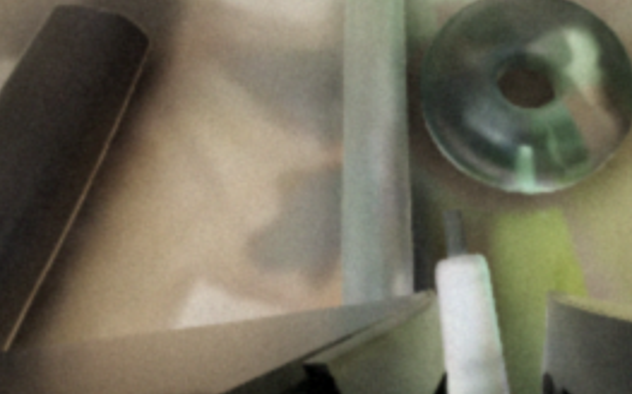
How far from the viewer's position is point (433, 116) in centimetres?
9.9

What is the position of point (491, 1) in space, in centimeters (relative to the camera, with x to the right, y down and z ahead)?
(3.8, -4.2, 9.9)

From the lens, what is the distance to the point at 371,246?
0.314 feet

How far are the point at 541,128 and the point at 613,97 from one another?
0.016m

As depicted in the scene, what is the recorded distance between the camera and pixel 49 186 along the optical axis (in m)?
0.112

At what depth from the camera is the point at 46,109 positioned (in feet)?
0.372

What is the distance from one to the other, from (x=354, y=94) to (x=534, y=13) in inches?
1.65

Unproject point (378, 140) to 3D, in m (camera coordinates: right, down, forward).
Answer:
(0.013, -0.011, 0.100)

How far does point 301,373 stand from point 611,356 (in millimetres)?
30

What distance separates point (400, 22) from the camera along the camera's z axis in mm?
108

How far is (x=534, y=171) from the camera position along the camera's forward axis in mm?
91

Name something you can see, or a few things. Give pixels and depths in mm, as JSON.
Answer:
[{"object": "long metal bar", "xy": [368, 236], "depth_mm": 96}, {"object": "dark round disc", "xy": [561, 25], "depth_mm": 94}]

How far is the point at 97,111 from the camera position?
0.381 ft

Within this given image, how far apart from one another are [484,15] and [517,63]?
0.045 feet

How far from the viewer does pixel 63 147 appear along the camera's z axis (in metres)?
0.113
